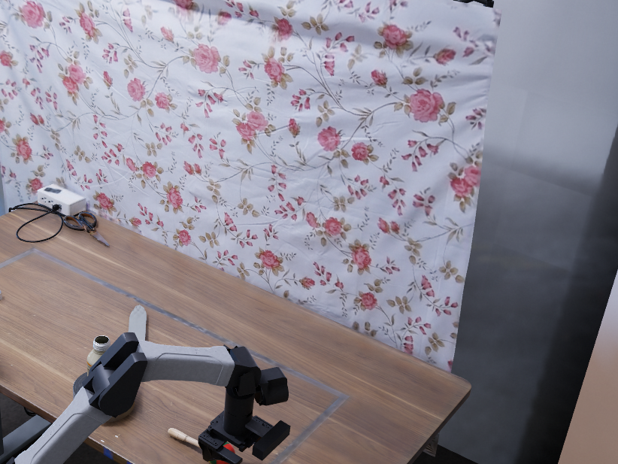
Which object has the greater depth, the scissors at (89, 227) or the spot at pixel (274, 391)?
scissors at (89, 227)
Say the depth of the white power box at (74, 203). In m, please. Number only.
2.84
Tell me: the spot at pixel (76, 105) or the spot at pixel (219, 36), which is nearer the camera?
spot at pixel (219, 36)
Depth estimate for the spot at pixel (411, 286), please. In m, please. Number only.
2.37
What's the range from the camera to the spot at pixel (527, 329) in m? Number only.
3.03
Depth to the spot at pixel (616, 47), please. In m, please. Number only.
2.55
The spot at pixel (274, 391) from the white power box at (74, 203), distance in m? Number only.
1.26
